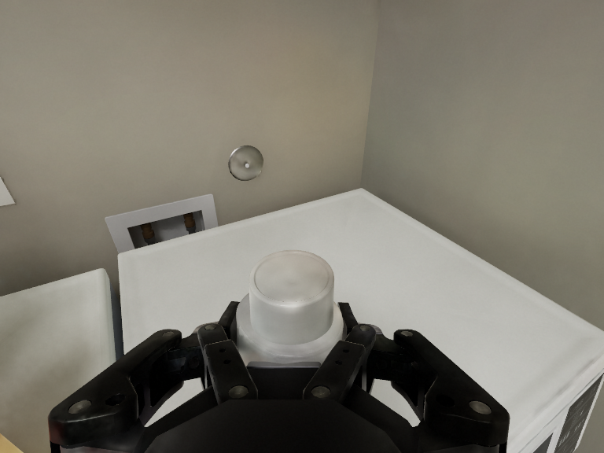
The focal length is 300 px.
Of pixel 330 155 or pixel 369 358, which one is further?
pixel 330 155

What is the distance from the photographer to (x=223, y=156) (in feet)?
2.75

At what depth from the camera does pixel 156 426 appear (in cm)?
8.9

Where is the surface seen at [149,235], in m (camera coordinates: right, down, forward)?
(-0.432, 0.026, 0.852)

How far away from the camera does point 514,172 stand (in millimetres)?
682

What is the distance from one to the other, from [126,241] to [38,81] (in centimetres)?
39.0

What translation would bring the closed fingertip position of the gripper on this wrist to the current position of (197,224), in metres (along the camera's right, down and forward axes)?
(-0.333, -0.063, 0.784)

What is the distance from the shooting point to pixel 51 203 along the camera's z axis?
680 millimetres

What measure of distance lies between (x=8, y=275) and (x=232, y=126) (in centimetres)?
63.9

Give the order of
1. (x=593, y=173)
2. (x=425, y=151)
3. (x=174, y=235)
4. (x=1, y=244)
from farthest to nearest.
(x=174, y=235) > (x=425, y=151) > (x=1, y=244) > (x=593, y=173)

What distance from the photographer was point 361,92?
98.3cm

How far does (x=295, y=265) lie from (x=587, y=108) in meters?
0.69

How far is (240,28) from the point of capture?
71.8 cm

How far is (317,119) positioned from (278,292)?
88.0 cm

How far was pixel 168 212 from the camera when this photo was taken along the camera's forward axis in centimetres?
82.5

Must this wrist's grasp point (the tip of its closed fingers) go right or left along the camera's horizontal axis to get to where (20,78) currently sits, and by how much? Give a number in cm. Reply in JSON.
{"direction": "left", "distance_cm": 52.3}

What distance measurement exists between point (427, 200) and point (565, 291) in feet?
1.29

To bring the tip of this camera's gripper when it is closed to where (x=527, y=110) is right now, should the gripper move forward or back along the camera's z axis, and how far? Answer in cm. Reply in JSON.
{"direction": "forward", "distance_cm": 43.3}

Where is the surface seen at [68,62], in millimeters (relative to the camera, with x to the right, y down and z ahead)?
(-460, -322, 589)

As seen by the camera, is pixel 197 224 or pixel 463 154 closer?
pixel 463 154

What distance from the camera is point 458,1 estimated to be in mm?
692

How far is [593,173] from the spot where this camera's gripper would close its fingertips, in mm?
684

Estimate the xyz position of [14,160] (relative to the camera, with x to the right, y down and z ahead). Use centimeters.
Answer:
(-58.8, -13.4, 61.4)

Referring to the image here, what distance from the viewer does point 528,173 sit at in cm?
65.9

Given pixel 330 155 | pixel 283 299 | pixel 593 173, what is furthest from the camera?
pixel 330 155

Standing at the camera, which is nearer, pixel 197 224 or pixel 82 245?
pixel 82 245

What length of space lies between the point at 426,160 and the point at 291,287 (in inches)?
33.39
